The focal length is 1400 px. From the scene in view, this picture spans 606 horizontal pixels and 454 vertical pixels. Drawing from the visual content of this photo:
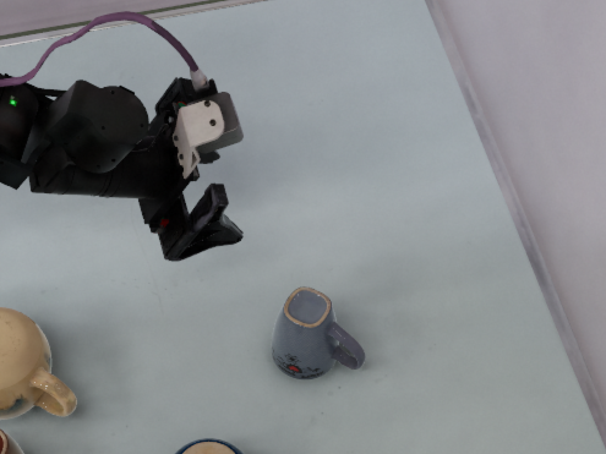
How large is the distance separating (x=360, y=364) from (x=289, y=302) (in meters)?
0.096

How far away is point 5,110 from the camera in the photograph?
1187 millimetres

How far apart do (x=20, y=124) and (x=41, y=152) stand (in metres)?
0.032

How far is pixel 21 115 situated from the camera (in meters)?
1.197

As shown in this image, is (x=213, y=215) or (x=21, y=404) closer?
(x=213, y=215)

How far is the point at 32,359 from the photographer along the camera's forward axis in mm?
1338

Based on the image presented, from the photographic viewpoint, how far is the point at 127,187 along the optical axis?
4.077ft

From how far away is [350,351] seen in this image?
137.9 centimetres

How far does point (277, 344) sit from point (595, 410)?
33.2cm

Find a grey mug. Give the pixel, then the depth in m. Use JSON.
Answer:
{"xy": [306, 311], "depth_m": 1.365}

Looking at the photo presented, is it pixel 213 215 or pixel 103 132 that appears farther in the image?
pixel 213 215

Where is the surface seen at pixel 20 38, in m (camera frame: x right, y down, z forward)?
(-0.339, -0.226, 1.680)

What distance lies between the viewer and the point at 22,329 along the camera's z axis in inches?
52.90

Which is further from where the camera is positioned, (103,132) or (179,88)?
(179,88)

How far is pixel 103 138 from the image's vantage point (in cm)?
115.0

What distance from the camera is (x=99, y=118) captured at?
1.154 meters

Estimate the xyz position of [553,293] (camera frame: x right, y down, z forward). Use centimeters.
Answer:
(26.9, 7.1, 150.2)
